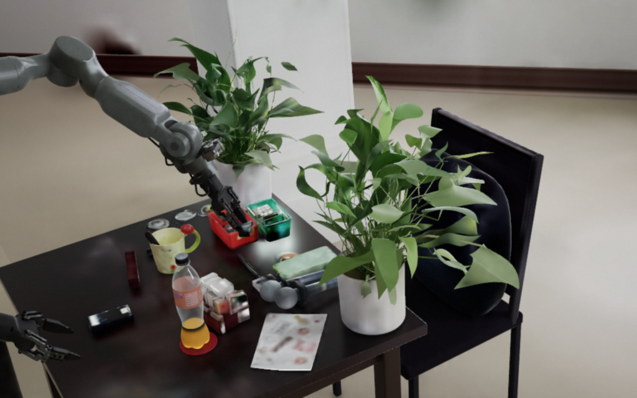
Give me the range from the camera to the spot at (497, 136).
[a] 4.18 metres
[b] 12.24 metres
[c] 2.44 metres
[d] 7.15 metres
c
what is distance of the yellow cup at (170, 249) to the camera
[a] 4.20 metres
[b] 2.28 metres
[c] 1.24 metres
b
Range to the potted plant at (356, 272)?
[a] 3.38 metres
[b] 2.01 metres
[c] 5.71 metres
b
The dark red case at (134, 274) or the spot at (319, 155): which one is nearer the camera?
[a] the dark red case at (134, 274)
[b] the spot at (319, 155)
b
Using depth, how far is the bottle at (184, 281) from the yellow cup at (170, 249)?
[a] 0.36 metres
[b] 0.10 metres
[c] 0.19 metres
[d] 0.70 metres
a
